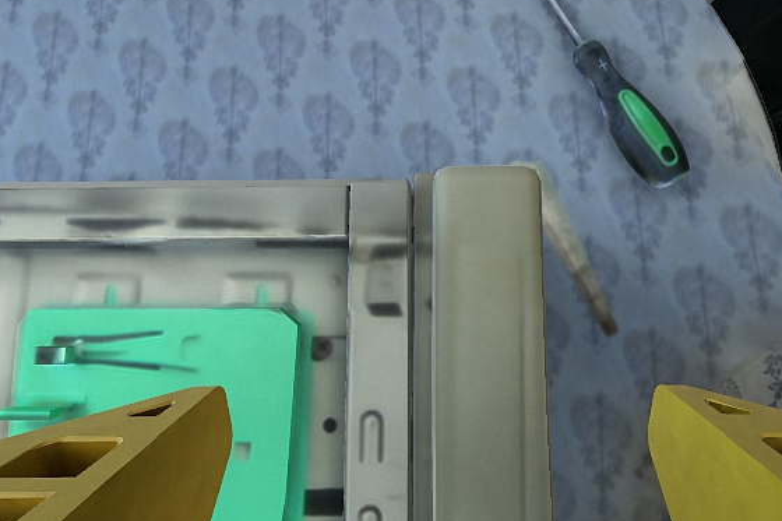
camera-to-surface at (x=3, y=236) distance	145 mm
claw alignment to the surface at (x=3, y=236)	Left 132 mm, up 5 mm
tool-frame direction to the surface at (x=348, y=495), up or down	Down
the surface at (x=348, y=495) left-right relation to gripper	Left
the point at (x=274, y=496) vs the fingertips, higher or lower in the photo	Lower
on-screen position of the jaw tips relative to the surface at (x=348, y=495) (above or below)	Above
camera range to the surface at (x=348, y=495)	128 mm
